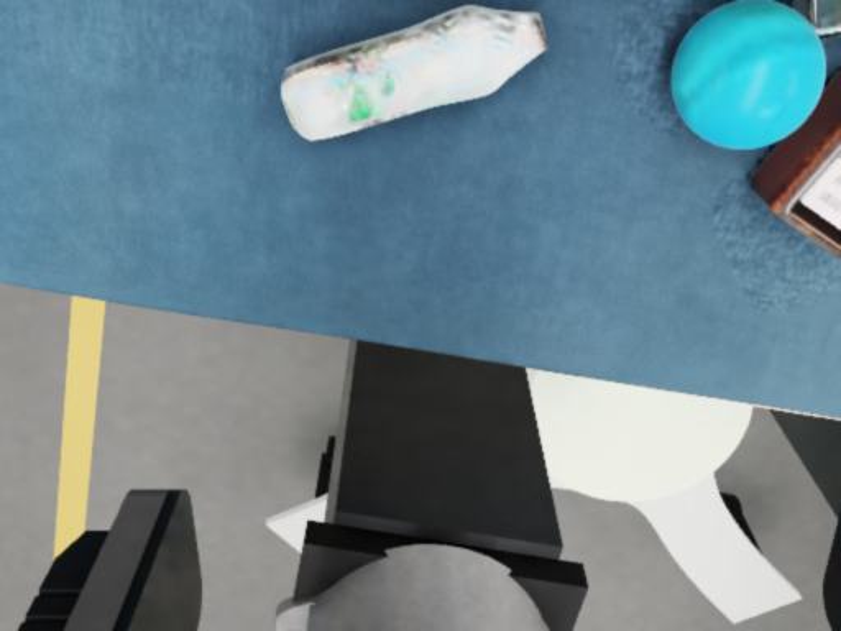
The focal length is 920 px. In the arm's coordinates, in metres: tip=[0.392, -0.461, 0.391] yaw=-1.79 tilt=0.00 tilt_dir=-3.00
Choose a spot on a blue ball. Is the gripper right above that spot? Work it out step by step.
Blue ball: at (753, 94)
Spot straight below the gripper: (448, 68)
Offset right in the picture ~ 0.123 m
Offset up in the picture ~ -0.003 m
Picture right, in the arm's axes = (cos(yaw), sin(yaw)) = (cos(-1.79), sin(-1.79)) = (-0.217, -0.976)
Picture up, in the arm's axes = (-sin(yaw), cos(yaw)) = (0.976, -0.217)
Move = offset right * picture right + offset up * picture up = 0.123 * (-0.217, -0.976) + (-0.003) * (0.976, -0.217) = (-0.030, -0.119) m
New position = tip + move = (0.392, -0.461) + (-0.030, -0.119) = (0.362, -0.580) m
Distance to move = sqrt((-0.030)**2 + (-0.119)**2) = 0.123 m
Lined up (within 0.02 m)? 0.123 >= 0.02, so no
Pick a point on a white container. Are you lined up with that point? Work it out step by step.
White container: at (309, 89)
Spot straight below the gripper: (448, 68)
Offset right in the picture ~ -0.061 m
Offset up in the picture ~ -0.010 m
Picture right, in the arm's axes = (cos(yaw), sin(yaw)) = (cos(-1.79), sin(-1.79)) = (-0.217, -0.976)
Picture up, in the arm's axes = (-sin(yaw), cos(yaw)) = (0.976, -0.217)
Move = offset right * picture right + offset up * picture up = -0.061 * (-0.217, -0.976) + (-0.010) * (0.976, -0.217) = (0.003, 0.062) m
New position = tip + move = (0.392, -0.461) + (0.003, 0.062) = (0.395, -0.399) m
Distance to move = sqrt(0.003**2 + 0.062**2) = 0.062 m
Lined up (within 0.02 m)? 0.062 >= 0.02, so no
